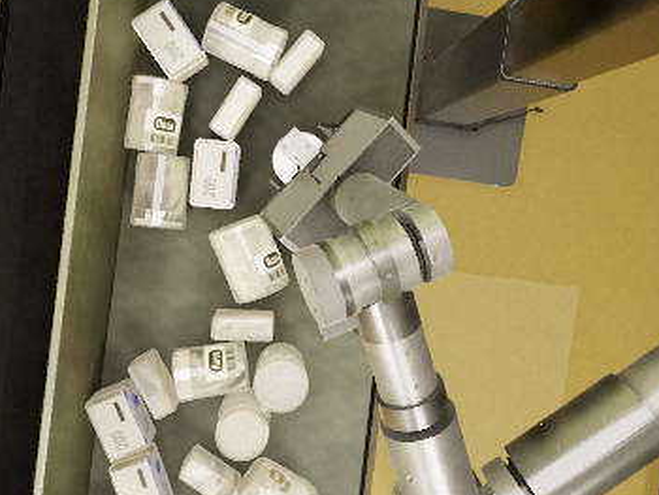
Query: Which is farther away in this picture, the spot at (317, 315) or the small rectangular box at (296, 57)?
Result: The small rectangular box at (296, 57).
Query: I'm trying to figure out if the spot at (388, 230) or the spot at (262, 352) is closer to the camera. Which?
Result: The spot at (388, 230).
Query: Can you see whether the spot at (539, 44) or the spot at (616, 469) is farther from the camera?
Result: The spot at (539, 44).
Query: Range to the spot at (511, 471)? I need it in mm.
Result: Approximately 618 millimeters.
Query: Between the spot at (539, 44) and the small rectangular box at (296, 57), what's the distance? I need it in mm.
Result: Approximately 502 millimeters.
